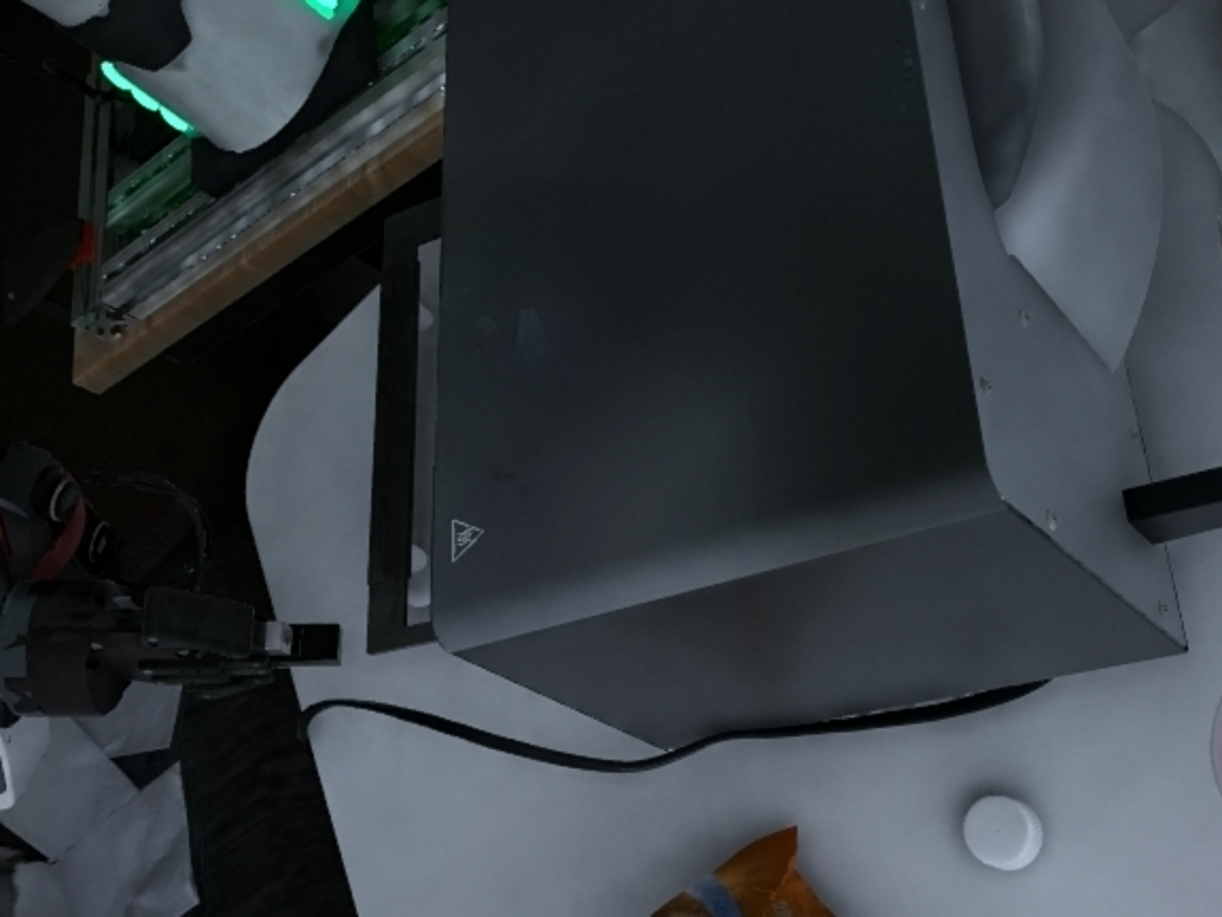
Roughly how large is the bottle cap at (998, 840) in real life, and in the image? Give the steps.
Real span ≈ 2.7 cm
Edge pixels: (987, 863), (1018, 800)
Span in the image = √((1018 - 987)² + (863 - 800)²) = 70 px
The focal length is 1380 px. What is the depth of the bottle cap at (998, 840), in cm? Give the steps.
Distance = focal length × real span / span in the image = 1380 × 2.7 / 70 = 53.2 cm
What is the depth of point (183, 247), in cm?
101.9
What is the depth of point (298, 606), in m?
0.85
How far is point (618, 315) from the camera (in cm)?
47.1
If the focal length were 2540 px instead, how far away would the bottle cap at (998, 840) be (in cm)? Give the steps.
Distance = focal length × real span / span in the image = 2540 × 2.7 / 70 = 98.0 cm
